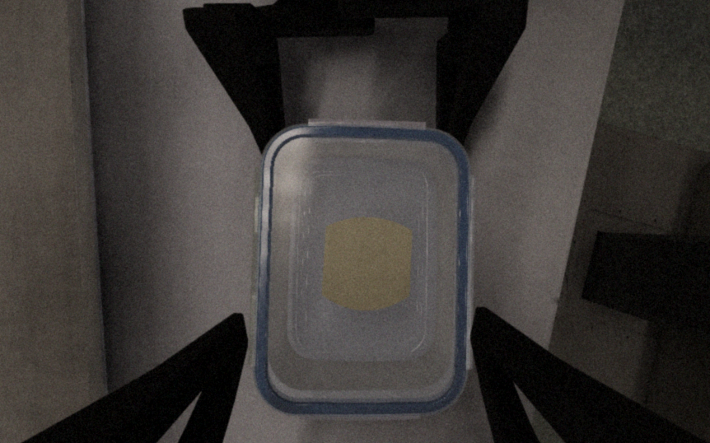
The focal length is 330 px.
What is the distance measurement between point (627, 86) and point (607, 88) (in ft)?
0.17

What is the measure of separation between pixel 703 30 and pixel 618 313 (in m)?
0.84

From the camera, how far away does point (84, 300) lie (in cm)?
17.7

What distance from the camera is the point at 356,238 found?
5.48 inches

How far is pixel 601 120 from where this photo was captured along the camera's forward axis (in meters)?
0.82

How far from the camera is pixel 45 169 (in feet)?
0.58

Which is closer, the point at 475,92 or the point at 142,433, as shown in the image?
the point at 142,433

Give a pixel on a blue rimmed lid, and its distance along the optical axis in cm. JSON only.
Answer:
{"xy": [326, 186], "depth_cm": 14.0}

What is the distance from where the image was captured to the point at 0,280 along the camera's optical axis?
6.94 inches

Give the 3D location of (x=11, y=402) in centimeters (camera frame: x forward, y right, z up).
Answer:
(17.6, -16.8, -8.8)

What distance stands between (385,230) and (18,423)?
0.674 feet

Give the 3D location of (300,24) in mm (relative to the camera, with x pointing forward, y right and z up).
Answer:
(161, -26, 96)

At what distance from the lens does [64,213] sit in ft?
0.58

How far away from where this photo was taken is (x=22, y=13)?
0.18m

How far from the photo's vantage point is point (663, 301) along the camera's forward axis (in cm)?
41.6

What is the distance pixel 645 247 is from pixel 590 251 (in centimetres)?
10.6

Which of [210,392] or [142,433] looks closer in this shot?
[142,433]
